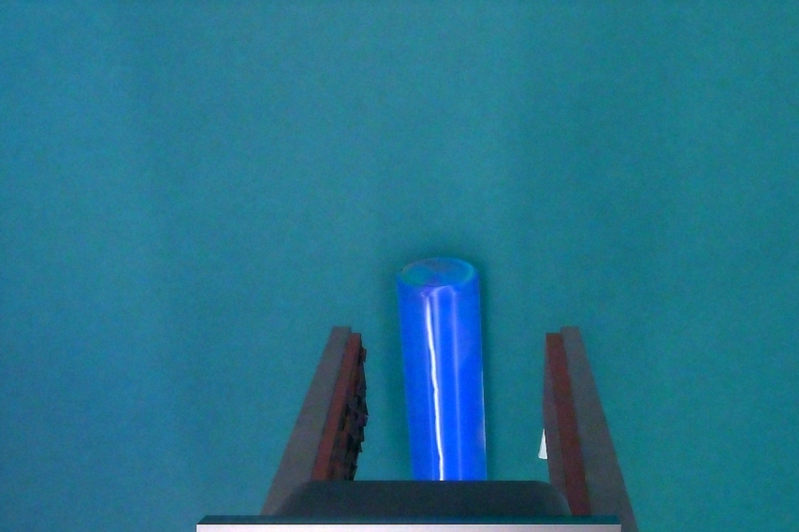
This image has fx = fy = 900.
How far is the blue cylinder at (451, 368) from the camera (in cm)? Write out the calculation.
Real size ~ 1.8 cm
Opposite edges: (404, 372), (482, 367)
Apparent size = sqrt((482 - 404)**2 + (372 - 367)**2) = 78 px
Depth = focal length * real size / apparent size = 900 * 1.8 / 78 = 20.8 cm
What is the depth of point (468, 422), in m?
0.205
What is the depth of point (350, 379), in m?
0.159
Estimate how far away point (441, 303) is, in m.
0.191
